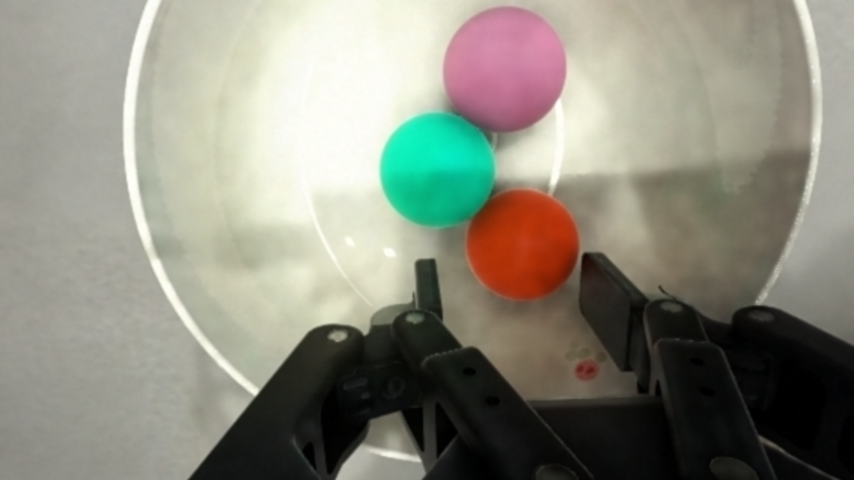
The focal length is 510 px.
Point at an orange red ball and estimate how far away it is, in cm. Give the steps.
Pixel: (505, 258)
Opposite edges: (465, 244), (579, 244)
Size in pixels = 579 − 465 = 114 px
True size ≈ 3.8 cm
Distance = focal length × true size ÷ size in pixels = 510 × 3.8 ÷ 114 = 17.0 cm
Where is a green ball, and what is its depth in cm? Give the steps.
Pixel: (449, 161)
Opposite edges: (437, 111), (437, 228)
Size in pixels = 228 − 111 = 117 px
True size ≈ 3.9 cm
Distance = focal length × true size ÷ size in pixels = 510 × 3.9 ÷ 117 = 17.0 cm
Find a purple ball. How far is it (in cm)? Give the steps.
Pixel: (494, 82)
Opposite edges: (504, 6), (504, 132)
Size in pixels = 132 − 6 = 126 px
True size ≈ 3.8 cm
Distance = focal length × true size ÷ size in pixels = 510 × 3.8 ÷ 126 = 15.4 cm
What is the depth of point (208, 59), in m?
0.142
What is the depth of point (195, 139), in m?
0.147
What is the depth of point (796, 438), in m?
0.113
